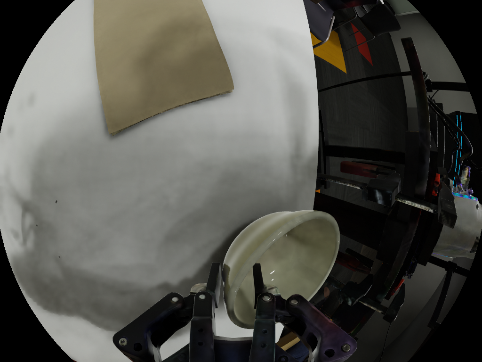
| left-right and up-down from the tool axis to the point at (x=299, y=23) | Right: 0.086 m, up: 0.295 m |
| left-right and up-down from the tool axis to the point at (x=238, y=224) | Right: 0.002 m, up: 0.034 m |
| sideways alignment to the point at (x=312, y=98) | Right: 0.094 m |
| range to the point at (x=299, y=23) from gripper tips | 0.316 m |
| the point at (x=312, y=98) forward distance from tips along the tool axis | 0.078 m |
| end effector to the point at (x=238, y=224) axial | 0.030 m |
